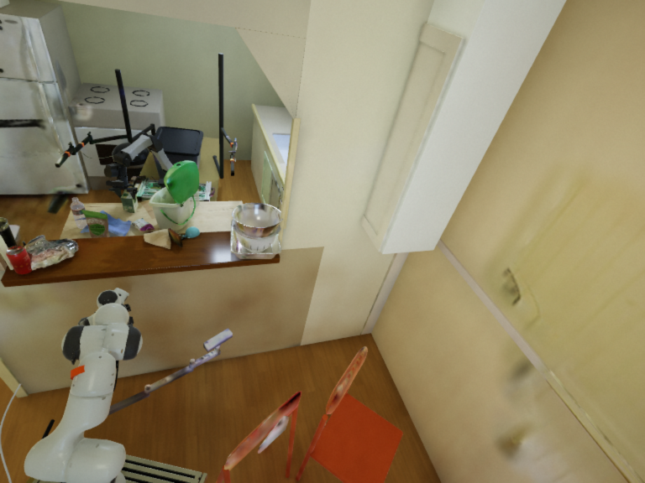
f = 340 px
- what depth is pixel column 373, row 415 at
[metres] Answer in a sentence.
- Judging by eye, pixel column 373, row 415 is 1.9 m from the camera.
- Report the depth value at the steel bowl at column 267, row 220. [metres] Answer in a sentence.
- The steel bowl at column 267, row 220 has a depth from the camera of 1.9 m.
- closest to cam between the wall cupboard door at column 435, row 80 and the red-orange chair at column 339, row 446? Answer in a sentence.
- Of the wall cupboard door at column 435, row 80 and the red-orange chair at column 339, row 446, the shallower in depth is the wall cupboard door.
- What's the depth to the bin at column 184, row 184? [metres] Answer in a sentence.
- Along the camera's viewing axis, the bin at column 184, row 184 is 1.9 m out.
